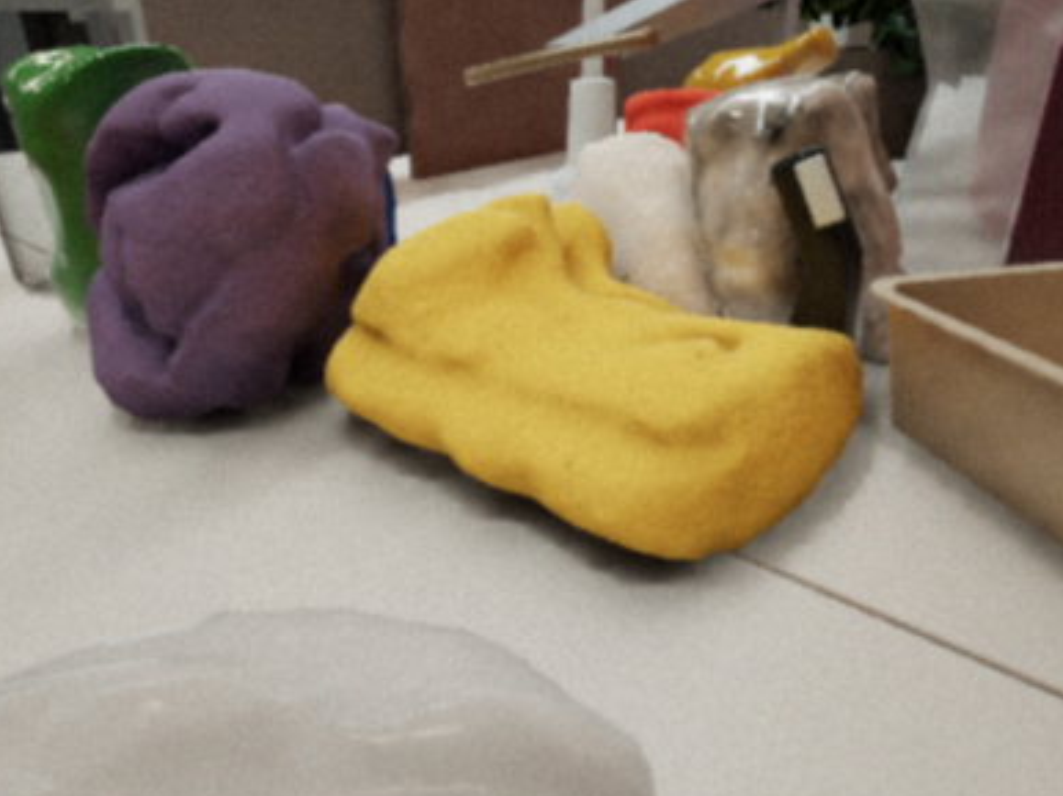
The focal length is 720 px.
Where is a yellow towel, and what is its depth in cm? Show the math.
Pixel: (466, 375)
Edges: (374, 265), (817, 484)
Apparent size = √((817 − 374)² + (484 − 265)²) = 494 px
Real size ≈ 13.9 cm
Distance from the camera = focal length × real size / apparent size = 720 × 13.9 / 494 = 20.3 cm
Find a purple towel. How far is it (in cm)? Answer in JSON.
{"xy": [191, 326], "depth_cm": 21.5}
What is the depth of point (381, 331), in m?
0.218
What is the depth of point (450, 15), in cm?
67.1
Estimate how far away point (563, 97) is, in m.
0.818
